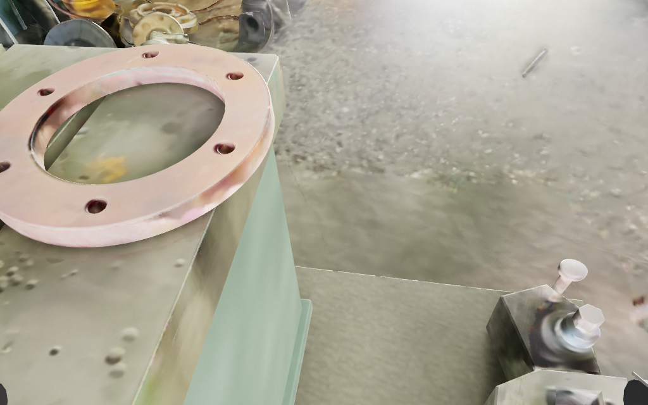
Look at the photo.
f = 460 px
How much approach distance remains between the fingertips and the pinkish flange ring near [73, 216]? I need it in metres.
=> 0.251 m
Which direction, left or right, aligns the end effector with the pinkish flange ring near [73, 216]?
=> left
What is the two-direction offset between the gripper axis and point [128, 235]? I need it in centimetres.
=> 14.6 cm to the left; 9.3 cm down
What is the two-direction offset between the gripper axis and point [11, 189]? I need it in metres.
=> 0.250 m to the left; 0.069 m down
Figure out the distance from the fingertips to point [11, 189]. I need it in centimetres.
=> 38.2 cm
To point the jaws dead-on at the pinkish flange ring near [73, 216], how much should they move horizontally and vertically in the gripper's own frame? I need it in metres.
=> 0.187 m to the left; 0.080 m down
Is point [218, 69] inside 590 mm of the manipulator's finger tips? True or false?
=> true
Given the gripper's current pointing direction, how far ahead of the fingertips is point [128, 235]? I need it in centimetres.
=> 24.7 cm
